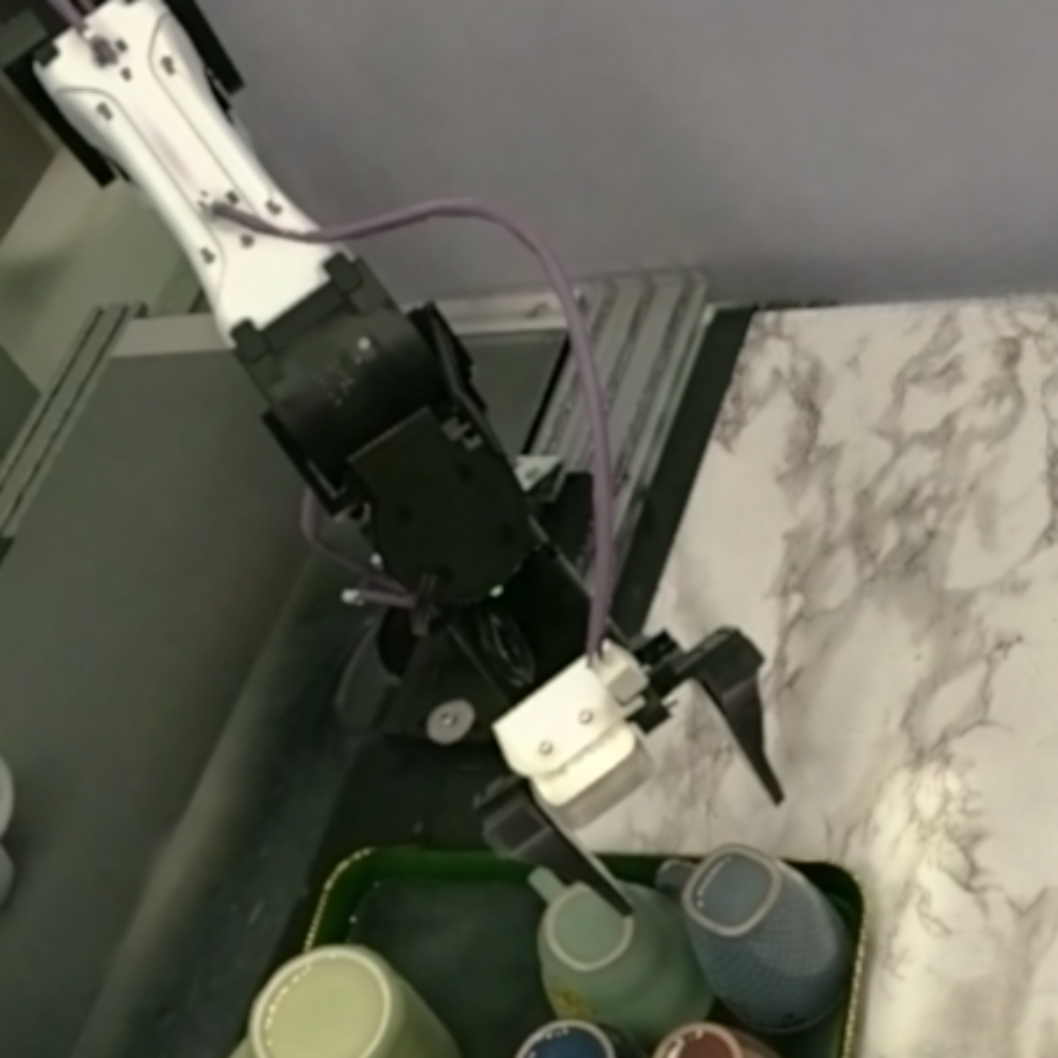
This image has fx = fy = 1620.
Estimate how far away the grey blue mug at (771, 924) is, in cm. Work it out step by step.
Actual size ≈ 6.4 cm
Endpoints: (701, 964), (822, 896)
Size in the image = sqrt((822 - 701)^2 + (964 - 896)^2) = 139 px
Distance from the camera = focal length * actual size / size in the image = 1620 * 6.4 / 139 = 74.6 cm
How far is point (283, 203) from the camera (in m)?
0.681
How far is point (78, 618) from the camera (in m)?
1.185
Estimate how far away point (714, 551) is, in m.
0.974
